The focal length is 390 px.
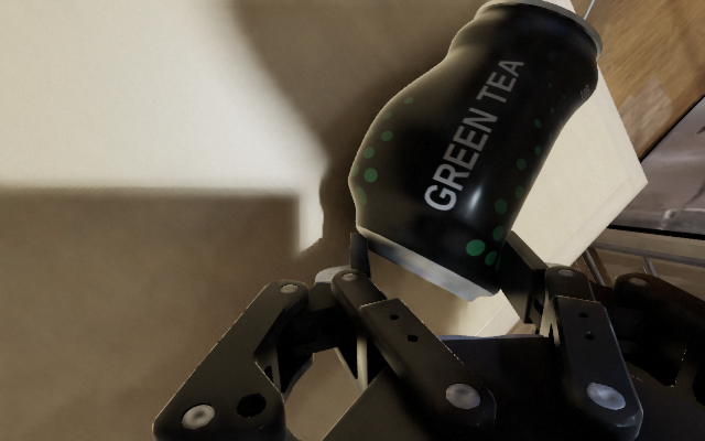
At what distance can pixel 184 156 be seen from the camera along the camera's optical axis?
16.1 cm

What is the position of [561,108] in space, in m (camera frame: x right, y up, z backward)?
(0.075, 0.040, -0.141)

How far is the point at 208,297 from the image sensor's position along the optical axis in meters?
0.170

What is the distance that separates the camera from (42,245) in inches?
5.77

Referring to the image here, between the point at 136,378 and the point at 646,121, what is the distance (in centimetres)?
171.5

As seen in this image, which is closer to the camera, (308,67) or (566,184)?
(308,67)

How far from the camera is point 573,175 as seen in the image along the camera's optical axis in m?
0.239

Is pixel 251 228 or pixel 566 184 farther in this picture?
pixel 566 184

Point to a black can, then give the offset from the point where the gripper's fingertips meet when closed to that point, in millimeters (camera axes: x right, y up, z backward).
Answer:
[461,138], offset (2, 39, 44)

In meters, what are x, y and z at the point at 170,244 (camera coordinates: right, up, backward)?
(-0.075, -0.010, -0.162)

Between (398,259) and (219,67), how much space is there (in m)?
0.107

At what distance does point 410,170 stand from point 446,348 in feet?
0.220

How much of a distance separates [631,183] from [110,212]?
11.68 inches

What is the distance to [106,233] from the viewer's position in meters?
0.154

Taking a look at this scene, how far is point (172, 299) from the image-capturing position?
165mm

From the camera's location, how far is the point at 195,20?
157 millimetres

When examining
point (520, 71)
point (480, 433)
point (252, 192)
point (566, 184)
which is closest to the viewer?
point (480, 433)

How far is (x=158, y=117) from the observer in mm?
156
